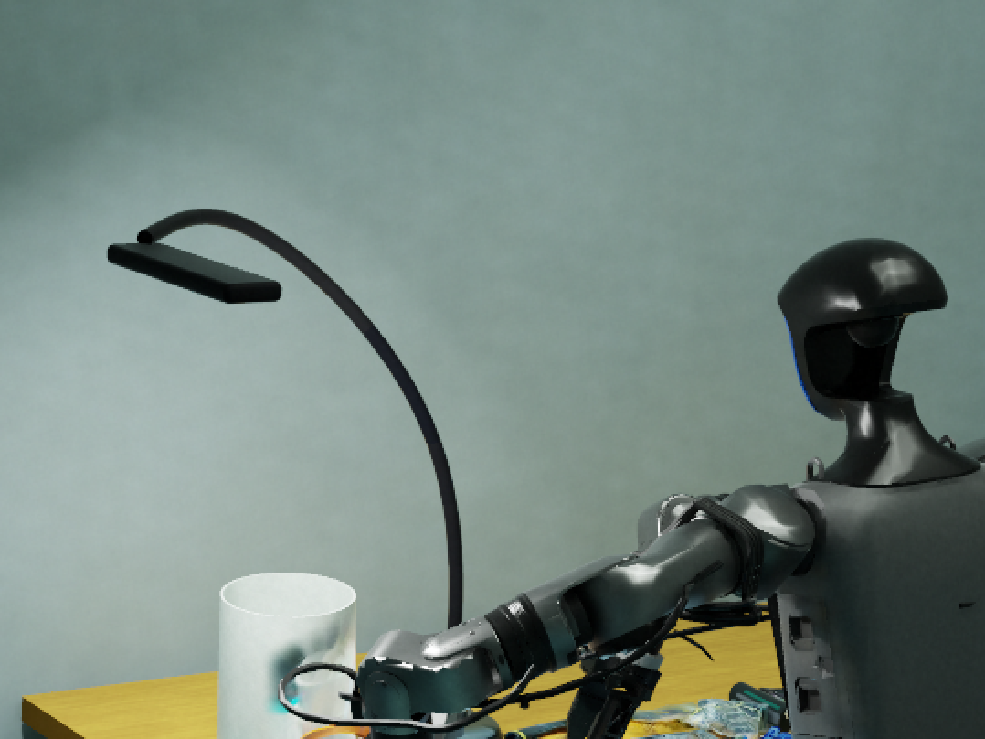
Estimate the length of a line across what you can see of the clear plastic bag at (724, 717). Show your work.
Actual size ≈ 8.0 cm
Endpoints: (687, 714), (767, 721)
Size in pixels = √((767 - 687)² + (721 - 714)²) = 80 px
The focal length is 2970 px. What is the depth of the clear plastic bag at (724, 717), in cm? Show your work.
Depth = focal length · actual size / size in pixels = 2970 · 8.0 / 80 = 297.0 cm
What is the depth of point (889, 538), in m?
2.413
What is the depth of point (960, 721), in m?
2.459
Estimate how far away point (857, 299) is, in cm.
242.2
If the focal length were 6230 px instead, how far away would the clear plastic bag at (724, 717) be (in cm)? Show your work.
Depth = focal length · actual size / size in pixels = 6230 · 8.0 / 80 = 623.0 cm
